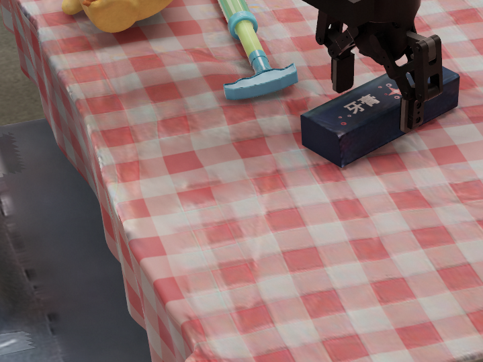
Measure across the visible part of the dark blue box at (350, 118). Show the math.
Real size ~ 6.4 cm
Opposite edges: (339, 95), (368, 153)
Size in pixels = sqrt((368 - 339)**2 + (153 - 95)**2) = 65 px
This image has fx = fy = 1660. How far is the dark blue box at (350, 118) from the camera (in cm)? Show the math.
Depth = focal length * real size / size in pixels = 1660 * 6.4 / 65 = 163.4 cm
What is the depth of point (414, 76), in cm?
154.4
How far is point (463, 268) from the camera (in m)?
1.424
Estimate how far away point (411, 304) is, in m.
1.382
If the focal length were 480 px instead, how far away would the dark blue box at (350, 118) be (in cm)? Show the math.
Depth = focal length * real size / size in pixels = 480 * 6.4 / 65 = 47.3 cm
